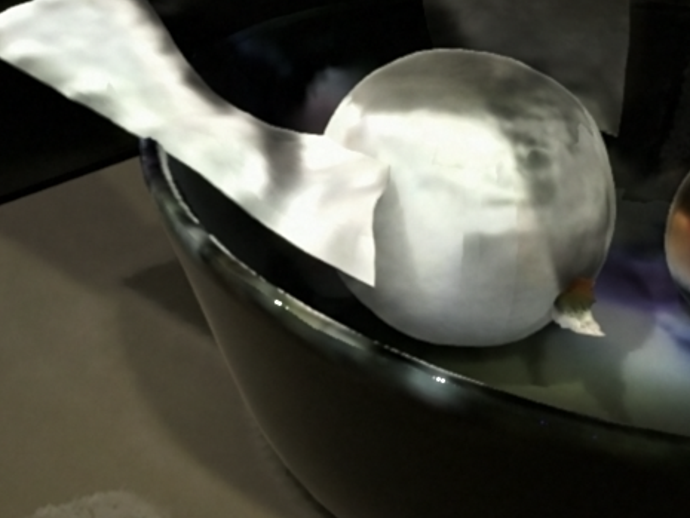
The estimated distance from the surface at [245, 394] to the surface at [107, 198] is 114 mm.
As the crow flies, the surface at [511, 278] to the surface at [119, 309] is 86 mm.
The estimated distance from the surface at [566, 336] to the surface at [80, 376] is 94 mm.
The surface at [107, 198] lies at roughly 270 mm from the camera.
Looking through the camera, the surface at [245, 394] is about 171 mm away.
